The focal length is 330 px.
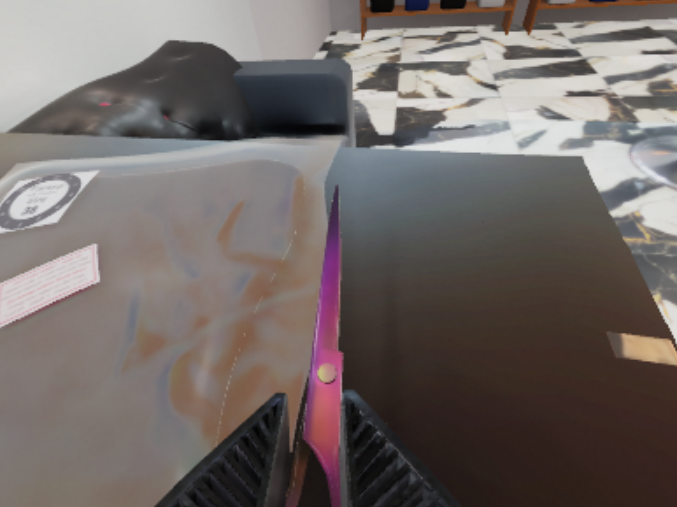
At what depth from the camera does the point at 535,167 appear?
0.771ft

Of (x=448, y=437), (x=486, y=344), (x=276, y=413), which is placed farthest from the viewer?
(x=486, y=344)

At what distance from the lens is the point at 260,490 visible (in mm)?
65

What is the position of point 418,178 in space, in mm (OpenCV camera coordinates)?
(59, -57, 238)

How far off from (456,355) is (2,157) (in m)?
0.440

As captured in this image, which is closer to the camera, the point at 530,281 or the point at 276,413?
the point at 276,413

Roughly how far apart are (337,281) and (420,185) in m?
0.134

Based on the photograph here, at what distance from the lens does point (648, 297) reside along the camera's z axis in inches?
6.46

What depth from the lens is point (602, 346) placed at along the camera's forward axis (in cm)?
15.1

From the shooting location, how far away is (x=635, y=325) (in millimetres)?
156

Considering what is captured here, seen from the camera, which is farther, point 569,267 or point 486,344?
point 569,267

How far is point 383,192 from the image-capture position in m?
0.231

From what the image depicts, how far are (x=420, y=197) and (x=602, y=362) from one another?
0.429 ft

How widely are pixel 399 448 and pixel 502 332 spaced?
109mm

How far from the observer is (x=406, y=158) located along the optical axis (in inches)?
10.04

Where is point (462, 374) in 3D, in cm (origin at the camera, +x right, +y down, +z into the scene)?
(5.5, 5.3, 14.8)

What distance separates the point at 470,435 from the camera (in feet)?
0.435
